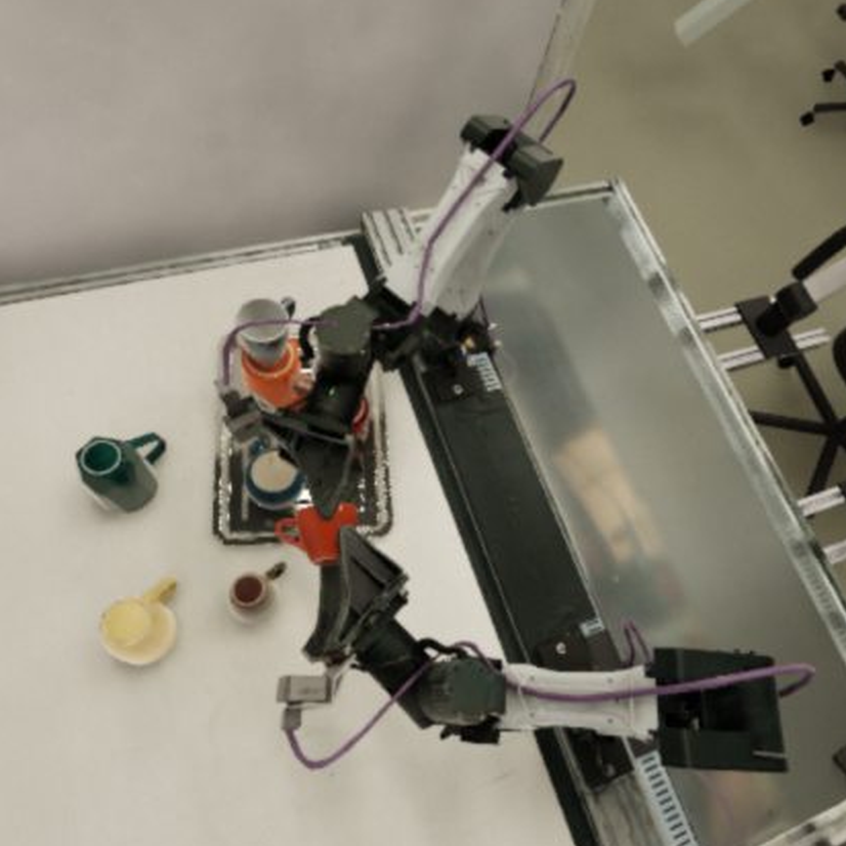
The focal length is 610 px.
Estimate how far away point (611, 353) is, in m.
1.112
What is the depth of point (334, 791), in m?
0.793
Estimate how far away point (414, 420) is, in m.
1.001
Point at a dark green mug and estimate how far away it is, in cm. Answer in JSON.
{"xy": [123, 468], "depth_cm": 78.6}
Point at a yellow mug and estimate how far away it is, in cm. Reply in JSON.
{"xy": [132, 642], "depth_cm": 72.2}
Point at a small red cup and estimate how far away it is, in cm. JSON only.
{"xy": [322, 537], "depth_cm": 62.2}
